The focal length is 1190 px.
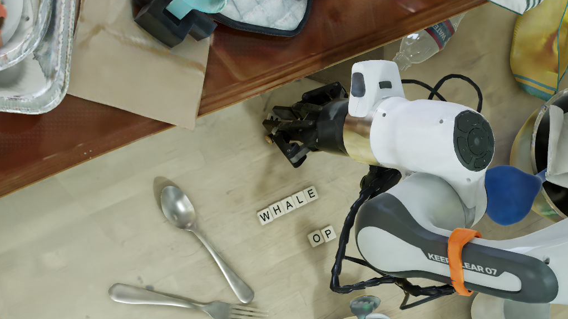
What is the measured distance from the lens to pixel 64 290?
1.52 m

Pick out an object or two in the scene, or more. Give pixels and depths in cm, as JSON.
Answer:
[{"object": "silver fork", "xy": [132, 292], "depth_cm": 154.9}, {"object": "foil pan", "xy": [28, 30], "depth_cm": 133.9}]

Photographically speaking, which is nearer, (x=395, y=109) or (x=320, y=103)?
(x=395, y=109)

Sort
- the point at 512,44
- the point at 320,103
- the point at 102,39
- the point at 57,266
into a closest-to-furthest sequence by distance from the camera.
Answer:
the point at 102,39, the point at 57,266, the point at 320,103, the point at 512,44

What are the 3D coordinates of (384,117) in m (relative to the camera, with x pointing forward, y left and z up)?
(1.435, -0.121, 0.051)

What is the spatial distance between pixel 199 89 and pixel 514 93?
60.3cm

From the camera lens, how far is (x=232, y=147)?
5.387ft

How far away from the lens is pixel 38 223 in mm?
1518

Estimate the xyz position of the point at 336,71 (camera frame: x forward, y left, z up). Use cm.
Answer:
(172.4, -7.6, 12.8)

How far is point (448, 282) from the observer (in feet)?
4.44

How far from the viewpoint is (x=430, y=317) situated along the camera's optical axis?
1.72 metres

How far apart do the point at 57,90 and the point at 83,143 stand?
0.09 metres

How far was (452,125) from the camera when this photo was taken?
1.36 metres

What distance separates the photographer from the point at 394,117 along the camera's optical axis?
1423 mm

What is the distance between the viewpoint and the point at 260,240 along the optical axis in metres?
1.64

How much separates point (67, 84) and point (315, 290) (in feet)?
1.67

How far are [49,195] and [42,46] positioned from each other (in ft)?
0.80

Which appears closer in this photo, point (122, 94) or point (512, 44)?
point (122, 94)
